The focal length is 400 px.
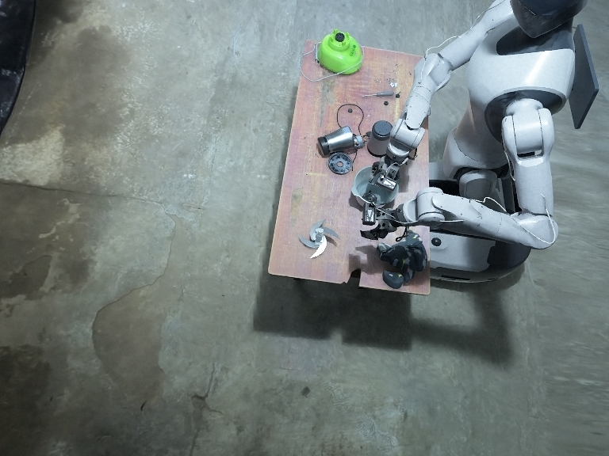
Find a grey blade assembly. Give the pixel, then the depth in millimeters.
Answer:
(318, 240), 1528 millimeters

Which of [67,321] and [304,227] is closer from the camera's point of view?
[304,227]

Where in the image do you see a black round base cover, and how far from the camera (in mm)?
[334, 162], 1714 mm

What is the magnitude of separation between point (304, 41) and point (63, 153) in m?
1.798

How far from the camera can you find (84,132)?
8.198ft

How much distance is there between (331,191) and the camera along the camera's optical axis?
1.660 meters

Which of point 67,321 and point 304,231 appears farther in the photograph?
point 67,321

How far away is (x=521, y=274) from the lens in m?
2.324

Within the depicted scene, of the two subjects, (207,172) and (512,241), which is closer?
(512,241)

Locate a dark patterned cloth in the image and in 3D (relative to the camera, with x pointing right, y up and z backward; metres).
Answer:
[404,256], at (0.367, -0.106, -1.470)

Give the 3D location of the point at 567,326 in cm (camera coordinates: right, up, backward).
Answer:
(145.3, -54.6, -221.8)

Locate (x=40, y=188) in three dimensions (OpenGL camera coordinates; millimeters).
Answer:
(-1534, 232, -2329)

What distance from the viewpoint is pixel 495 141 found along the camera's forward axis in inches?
53.99

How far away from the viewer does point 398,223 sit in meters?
1.238

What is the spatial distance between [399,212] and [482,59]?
1.725 ft

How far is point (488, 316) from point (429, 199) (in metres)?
1.359

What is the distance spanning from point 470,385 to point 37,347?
7.163ft

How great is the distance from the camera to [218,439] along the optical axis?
6.172 feet

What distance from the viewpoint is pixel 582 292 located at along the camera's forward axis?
2.305 meters

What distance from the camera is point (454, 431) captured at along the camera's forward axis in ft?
6.454
